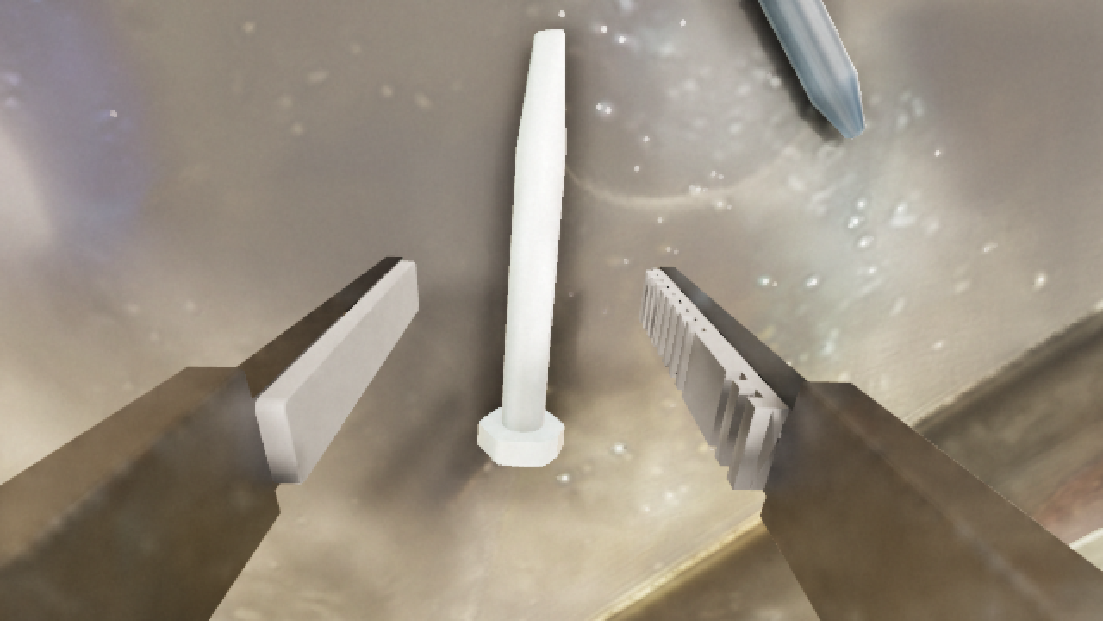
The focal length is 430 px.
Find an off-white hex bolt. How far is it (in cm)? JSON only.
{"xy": [529, 294], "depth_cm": 15.6}
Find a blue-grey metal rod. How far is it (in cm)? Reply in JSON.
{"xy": [809, 54], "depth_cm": 14.5}
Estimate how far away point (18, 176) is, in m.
0.159
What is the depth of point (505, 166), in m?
0.164
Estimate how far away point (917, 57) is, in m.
0.158
